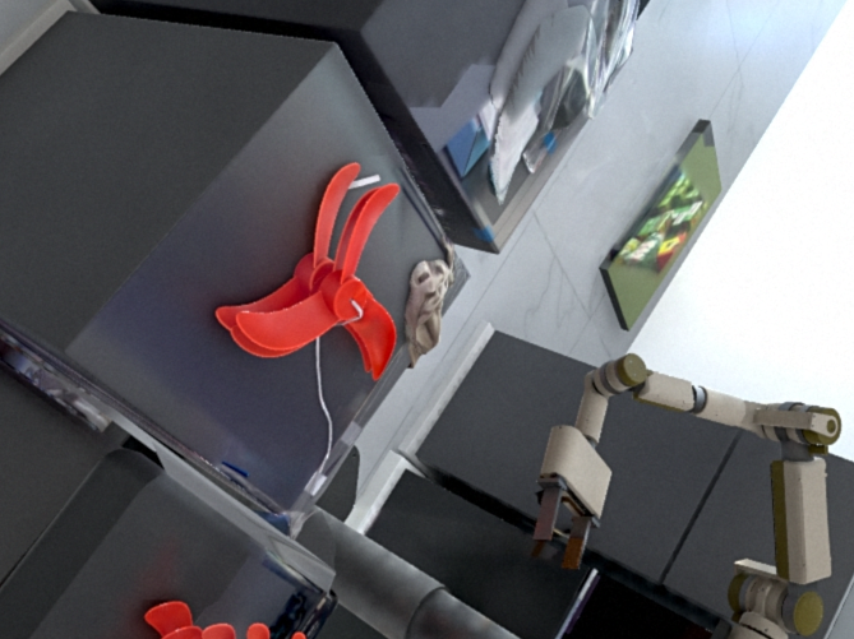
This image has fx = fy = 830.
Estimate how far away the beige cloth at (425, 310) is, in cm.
157.5
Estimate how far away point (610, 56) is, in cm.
173.6
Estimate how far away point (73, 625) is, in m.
1.024
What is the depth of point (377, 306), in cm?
132.3
